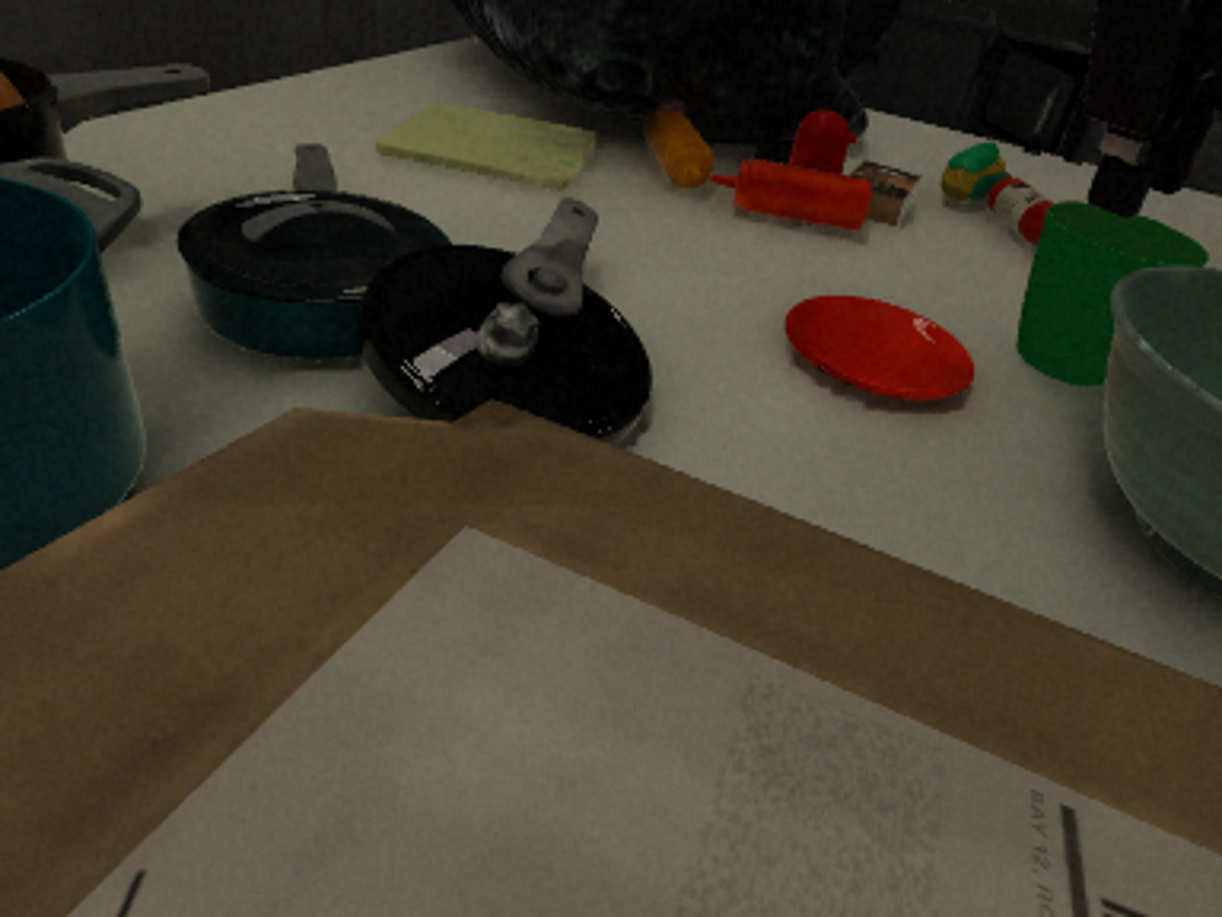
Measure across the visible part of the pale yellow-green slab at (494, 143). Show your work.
Actual size ≈ 14.0 cm
Edges: (398, 124), (585, 162)
Size in the image = √((585 − 398)² + (162 − 124)²) = 191 px
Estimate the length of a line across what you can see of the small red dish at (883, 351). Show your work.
Actual size ≈ 9.9 cm
Edges: (786, 316), (973, 379)
Size in the image = √((973 − 786)² + (379 − 316)²) = 197 px
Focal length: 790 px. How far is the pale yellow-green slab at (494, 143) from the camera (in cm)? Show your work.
Distance from the camera = focal length × actual size / size in the image = 790 × 14.0 / 191 = 57.9 cm
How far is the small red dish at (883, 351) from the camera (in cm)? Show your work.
Distance from the camera = focal length × actual size / size in the image = 790 × 9.9 / 197 = 39.7 cm
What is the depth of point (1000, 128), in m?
1.900
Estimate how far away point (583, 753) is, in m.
0.089
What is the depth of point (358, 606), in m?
0.100
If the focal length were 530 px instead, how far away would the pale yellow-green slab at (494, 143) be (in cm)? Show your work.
Distance from the camera = focal length × actual size / size in the image = 530 × 14.0 / 191 = 38.8 cm
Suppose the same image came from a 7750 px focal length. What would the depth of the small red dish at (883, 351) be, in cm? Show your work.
Distance from the camera = focal length × actual size / size in the image = 7750 × 9.9 / 197 = 389.5 cm
